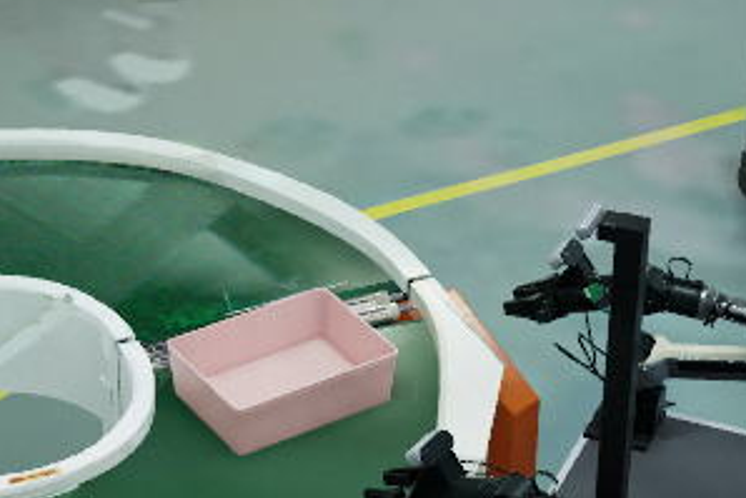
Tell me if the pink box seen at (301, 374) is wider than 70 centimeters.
no
